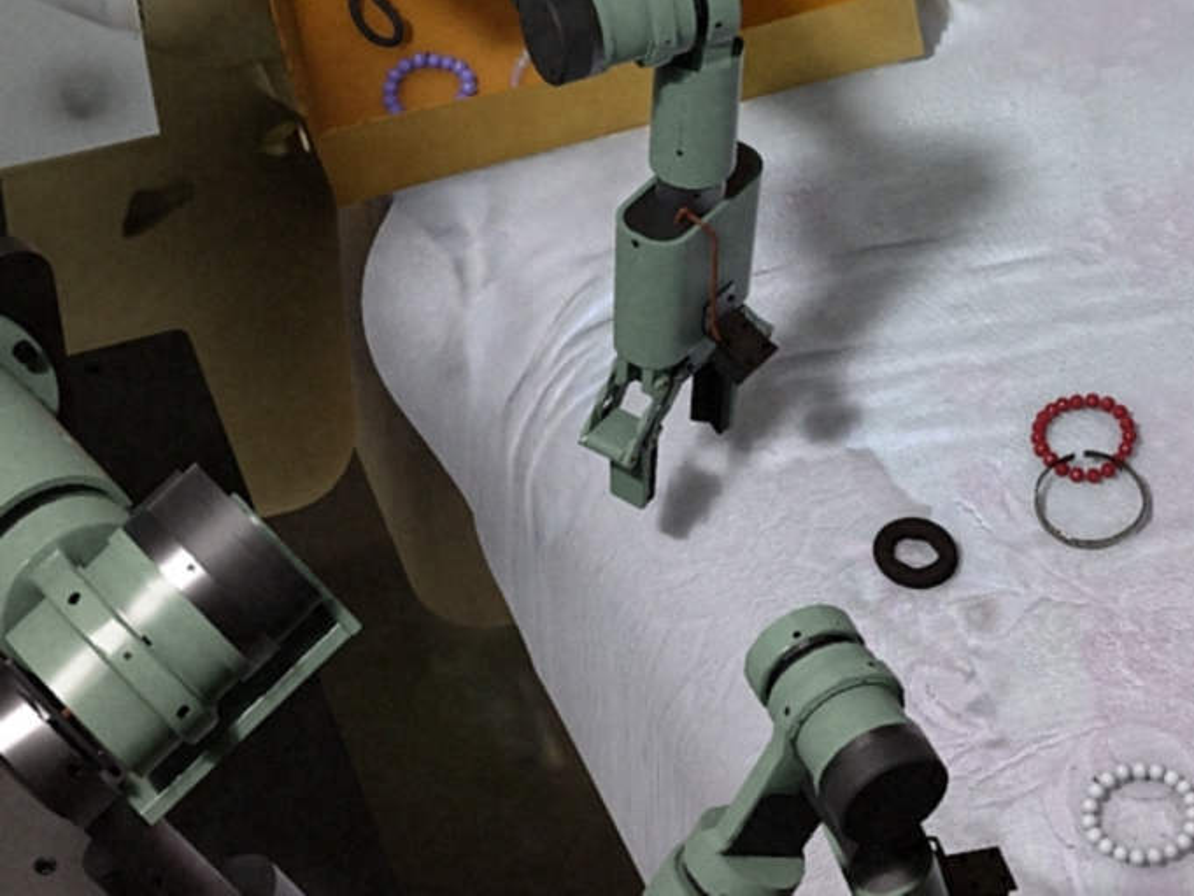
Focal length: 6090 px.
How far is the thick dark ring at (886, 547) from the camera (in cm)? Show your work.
Real size ≈ 4.7 cm
Edge pixels: (873, 553), (956, 553)
Size in the image = 956 - 873 = 83 px
Depth = focal length · real size / size in the image = 6090 · 4.7 / 83 = 344.9 cm
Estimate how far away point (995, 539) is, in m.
3.396
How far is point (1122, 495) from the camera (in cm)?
342.0
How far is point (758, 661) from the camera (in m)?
2.805
